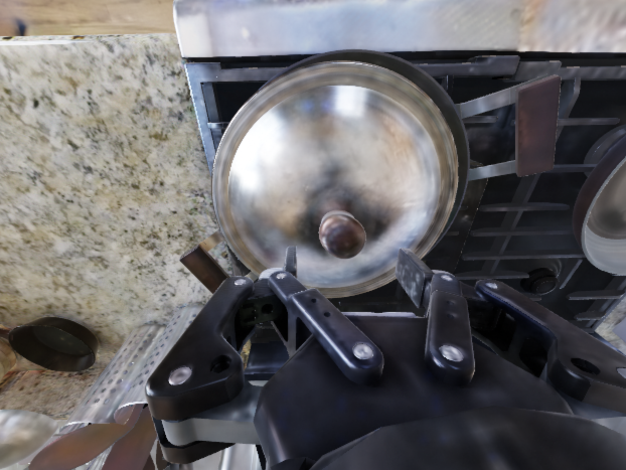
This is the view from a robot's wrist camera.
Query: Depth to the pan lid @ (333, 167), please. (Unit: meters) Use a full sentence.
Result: Looking through the camera, the pan lid @ (333, 167) is about 0.210 meters away.
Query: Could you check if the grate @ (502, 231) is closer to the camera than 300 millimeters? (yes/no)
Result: no
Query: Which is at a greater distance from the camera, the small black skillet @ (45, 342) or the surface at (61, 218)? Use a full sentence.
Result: Given the small black skillet @ (45, 342) and the surface at (61, 218), the farther one from the lens is the small black skillet @ (45, 342).
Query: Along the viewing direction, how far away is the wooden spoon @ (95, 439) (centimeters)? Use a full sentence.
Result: The depth of the wooden spoon @ (95, 439) is 32.1 centimeters.
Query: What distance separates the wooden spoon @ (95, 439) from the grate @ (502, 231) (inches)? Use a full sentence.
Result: distance from the wooden spoon @ (95, 439) to the grate @ (502, 231) is roughly 25.9 inches
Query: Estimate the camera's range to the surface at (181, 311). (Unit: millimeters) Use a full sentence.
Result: The surface at (181, 311) lies at roughly 467 millimeters from the camera.
